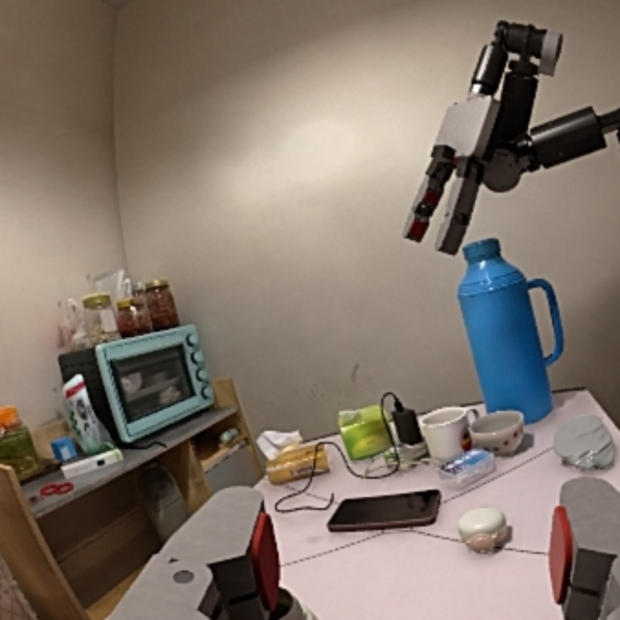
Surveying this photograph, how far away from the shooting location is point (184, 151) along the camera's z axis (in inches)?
59.77

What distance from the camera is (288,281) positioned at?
4.557ft

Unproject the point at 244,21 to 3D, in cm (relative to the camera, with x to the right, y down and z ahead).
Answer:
(-31.1, -107.3, 136.8)

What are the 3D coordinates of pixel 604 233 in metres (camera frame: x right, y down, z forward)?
(0.821, -0.198, 0.980)

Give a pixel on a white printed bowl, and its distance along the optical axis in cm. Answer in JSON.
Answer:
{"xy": [503, 433], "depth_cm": 62.9}

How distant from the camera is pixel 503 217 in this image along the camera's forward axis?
1095 mm

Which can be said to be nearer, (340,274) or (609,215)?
(609,215)

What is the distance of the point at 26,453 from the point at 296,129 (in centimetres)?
127.6

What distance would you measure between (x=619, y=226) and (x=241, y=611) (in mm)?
1268

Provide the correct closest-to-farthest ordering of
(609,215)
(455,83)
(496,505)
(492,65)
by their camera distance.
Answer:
(496,505)
(492,65)
(609,215)
(455,83)

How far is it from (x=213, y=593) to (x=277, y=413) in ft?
4.608

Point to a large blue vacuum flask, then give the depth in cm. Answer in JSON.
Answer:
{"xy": [509, 387], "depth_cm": 73.4}

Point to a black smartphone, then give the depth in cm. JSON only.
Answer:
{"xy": [386, 518], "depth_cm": 56.9}

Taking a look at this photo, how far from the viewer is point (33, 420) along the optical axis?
1.162 metres

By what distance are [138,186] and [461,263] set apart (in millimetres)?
1299

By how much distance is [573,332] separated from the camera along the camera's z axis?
105.3 centimetres

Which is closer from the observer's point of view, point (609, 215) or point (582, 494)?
point (582, 494)

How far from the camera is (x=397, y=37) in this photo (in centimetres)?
114.8

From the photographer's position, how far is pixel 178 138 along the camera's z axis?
1.526 m

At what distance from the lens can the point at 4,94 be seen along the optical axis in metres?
1.145
